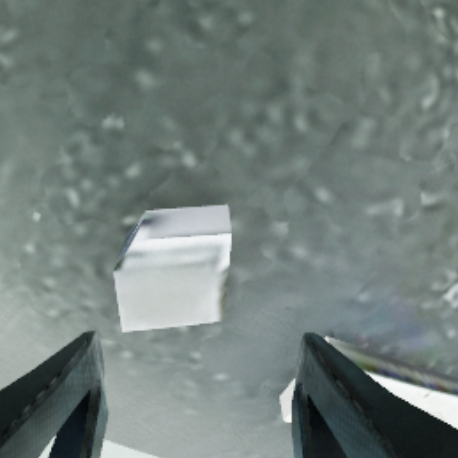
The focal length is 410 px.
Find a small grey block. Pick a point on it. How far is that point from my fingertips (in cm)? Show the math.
Where the fingertips would meet: at (197, 357), depth ≈ 9.5 cm
Small grey block: at (156, 283), depth ≈ 11.6 cm
Ahead = object depth − fingertip depth = 11.6 − 9.5 = 2.1 cm
Right of the fingertips ≈ -1.1 cm
Down from the fingertips ≈ -1.5 cm
Total distance = √(ahead² + right² + down²) = √(2.1² + (-1.1)² + (-1.5)²) = 2.8 cm
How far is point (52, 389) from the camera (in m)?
0.064
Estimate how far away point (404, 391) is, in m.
0.141
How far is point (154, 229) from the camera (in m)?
0.116
